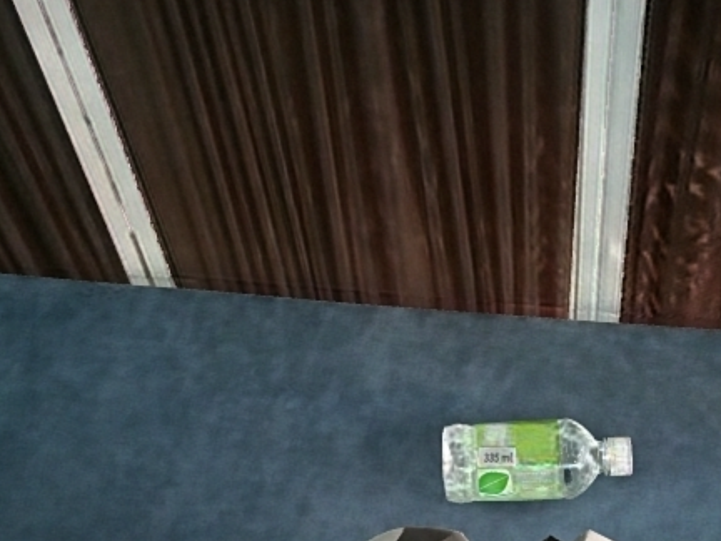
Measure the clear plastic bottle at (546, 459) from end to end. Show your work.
True size ≈ 14.3 cm
Endpoints: (442, 464), (610, 456)
Size in pixels = √((610 − 442)² + (464 − 456)²) = 168 px
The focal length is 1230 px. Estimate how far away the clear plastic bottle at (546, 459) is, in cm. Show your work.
Depth = focal length × true size / size in pixels = 1230 × 14.3 / 168 = 104.7 cm
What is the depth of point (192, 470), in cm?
110.0
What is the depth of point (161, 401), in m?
1.147
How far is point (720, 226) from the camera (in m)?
1.308
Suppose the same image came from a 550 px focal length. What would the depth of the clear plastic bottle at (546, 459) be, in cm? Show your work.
Depth = focal length × true size / size in pixels = 550 × 14.3 / 168 = 46.8 cm
